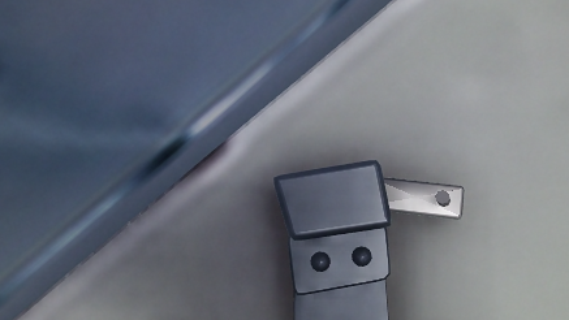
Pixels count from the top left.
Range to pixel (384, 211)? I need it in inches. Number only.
4.8

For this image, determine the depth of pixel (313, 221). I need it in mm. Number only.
122

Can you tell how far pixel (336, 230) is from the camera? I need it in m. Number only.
0.122

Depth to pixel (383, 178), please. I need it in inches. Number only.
4.9

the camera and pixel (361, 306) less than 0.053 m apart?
no

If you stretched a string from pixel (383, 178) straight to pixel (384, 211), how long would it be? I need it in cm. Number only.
0.7

